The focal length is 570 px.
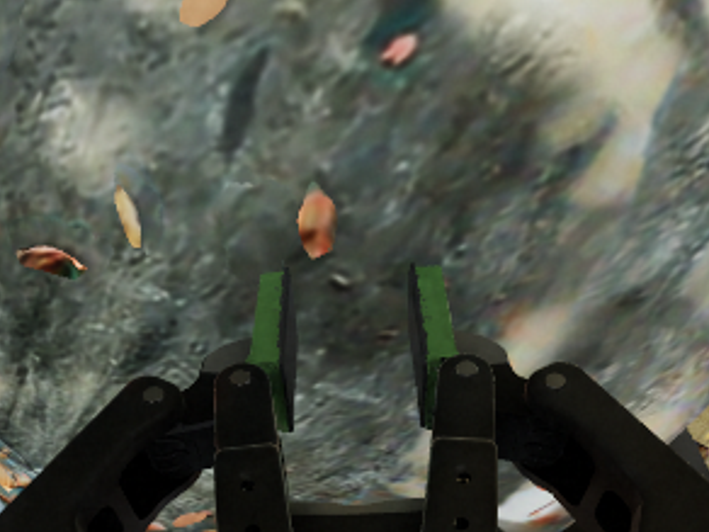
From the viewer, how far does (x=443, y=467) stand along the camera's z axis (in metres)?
0.09

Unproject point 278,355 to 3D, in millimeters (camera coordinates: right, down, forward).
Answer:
(-17, 20, 126)

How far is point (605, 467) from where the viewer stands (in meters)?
0.10

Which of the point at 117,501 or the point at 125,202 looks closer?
the point at 117,501

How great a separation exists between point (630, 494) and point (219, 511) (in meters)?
0.07

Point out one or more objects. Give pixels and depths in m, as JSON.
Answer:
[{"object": "wood chip", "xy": [321, 239], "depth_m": 0.186}]

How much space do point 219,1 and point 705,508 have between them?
0.16m

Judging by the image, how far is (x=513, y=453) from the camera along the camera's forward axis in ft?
0.39

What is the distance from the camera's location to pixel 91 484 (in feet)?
0.31

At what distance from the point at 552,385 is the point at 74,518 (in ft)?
0.31

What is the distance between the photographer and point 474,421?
0.349 ft

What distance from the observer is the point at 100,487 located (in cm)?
9.6

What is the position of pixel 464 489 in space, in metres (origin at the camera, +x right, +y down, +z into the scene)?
(0.018, 0.037, 0.090)

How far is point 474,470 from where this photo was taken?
0.09 m

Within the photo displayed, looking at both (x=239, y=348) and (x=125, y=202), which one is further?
(x=125, y=202)

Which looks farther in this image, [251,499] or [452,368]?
[452,368]

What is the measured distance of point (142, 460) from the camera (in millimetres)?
124

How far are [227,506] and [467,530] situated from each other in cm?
3.8
